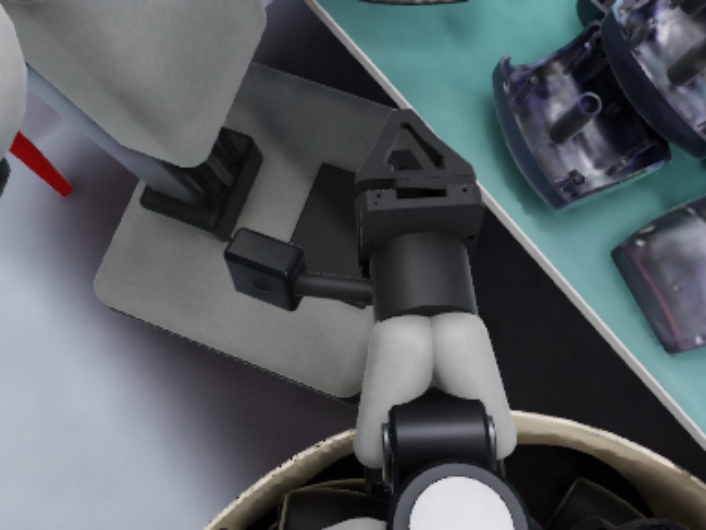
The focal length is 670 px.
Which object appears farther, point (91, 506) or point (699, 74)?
point (91, 506)

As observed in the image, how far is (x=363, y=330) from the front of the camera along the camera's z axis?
102.3 centimetres

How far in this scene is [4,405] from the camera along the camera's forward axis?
125.9 cm

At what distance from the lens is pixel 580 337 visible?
1.191 meters

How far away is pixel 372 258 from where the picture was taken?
1.243ft

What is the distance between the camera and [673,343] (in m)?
0.489

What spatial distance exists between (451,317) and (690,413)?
10.62 inches

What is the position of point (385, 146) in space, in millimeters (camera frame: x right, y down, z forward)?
(19, -70, 397)

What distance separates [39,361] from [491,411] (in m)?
1.141

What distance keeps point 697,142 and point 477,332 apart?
22.5 cm

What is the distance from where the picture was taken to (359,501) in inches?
24.03

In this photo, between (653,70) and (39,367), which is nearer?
(653,70)

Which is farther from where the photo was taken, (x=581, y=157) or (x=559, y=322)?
(x=559, y=322)

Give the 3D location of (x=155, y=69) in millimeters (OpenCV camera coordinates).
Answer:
(-134, -132, 455)

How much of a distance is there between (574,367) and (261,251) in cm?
94.4

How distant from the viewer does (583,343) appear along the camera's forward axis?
118.9cm

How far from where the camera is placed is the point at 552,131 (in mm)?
534
